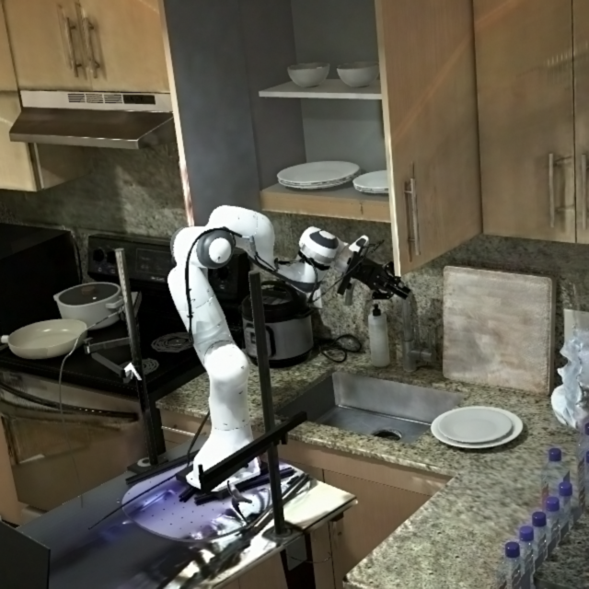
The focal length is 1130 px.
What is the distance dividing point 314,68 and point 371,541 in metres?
1.455

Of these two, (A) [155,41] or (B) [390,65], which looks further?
(A) [155,41]

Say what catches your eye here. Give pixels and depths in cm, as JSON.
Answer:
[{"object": "cabinet door", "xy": [444, 155], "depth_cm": 299.5}, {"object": "wooden cutting board", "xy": [477, 332], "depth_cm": 360.3}, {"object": "dinner plate", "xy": [517, 428], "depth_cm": 328.9}]

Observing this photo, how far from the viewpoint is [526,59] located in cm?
294.5

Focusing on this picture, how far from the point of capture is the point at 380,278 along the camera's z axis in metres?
3.339

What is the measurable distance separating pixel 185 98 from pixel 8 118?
4.045 feet

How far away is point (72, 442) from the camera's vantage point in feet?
13.134

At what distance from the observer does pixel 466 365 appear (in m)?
3.653

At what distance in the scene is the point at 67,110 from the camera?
3992 mm

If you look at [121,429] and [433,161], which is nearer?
[433,161]

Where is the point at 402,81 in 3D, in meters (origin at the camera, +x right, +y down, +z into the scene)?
(0.267, -0.526, 2.804)

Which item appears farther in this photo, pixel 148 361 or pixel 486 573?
pixel 148 361

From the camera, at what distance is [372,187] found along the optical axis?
341.1 cm

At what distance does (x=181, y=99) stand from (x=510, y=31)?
925mm

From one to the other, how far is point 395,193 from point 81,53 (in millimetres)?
1535

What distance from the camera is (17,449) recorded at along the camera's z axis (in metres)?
4.215

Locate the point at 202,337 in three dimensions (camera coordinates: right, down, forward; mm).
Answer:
(-252, 118, 3120)

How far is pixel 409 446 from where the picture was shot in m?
3.296
